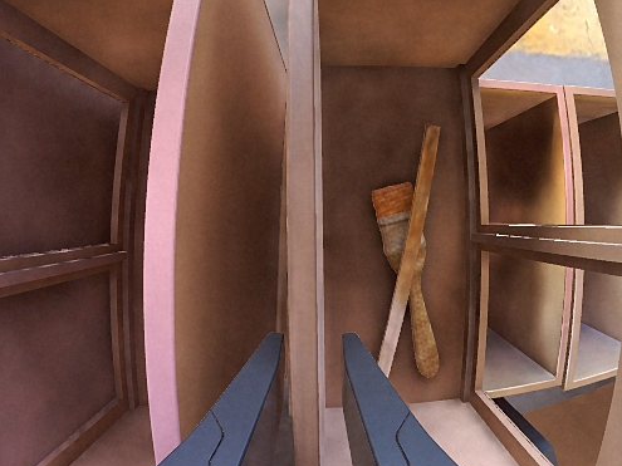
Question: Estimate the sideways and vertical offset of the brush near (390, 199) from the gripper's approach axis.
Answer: 5.0 cm right and 2.9 cm down

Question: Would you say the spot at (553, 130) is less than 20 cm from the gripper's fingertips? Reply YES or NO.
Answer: NO

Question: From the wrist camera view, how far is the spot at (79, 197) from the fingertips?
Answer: 20.2 cm

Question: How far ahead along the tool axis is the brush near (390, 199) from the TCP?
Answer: 15.9 cm

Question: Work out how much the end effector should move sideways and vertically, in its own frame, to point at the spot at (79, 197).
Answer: 15.8 cm left and 1.3 cm down

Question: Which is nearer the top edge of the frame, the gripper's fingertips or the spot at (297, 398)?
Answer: the gripper's fingertips

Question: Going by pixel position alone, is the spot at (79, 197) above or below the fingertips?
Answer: above

